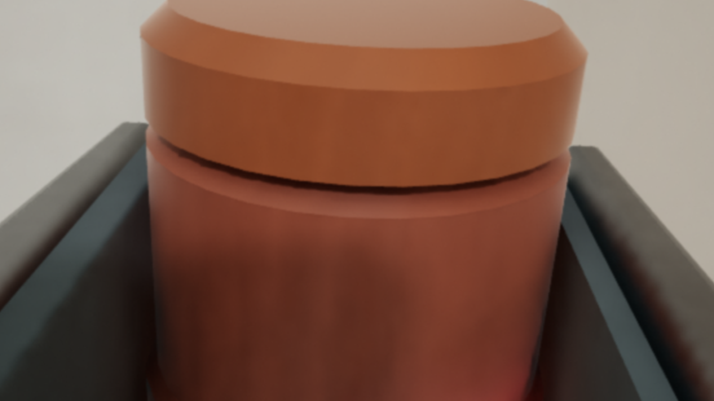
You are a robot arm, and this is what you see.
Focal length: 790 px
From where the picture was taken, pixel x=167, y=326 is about 0.060 m away.
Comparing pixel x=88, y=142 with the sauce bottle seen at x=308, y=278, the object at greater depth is pixel x=88, y=142.
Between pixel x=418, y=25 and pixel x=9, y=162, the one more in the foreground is pixel x=418, y=25.
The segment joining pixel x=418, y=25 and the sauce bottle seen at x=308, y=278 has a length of 0.018 m.
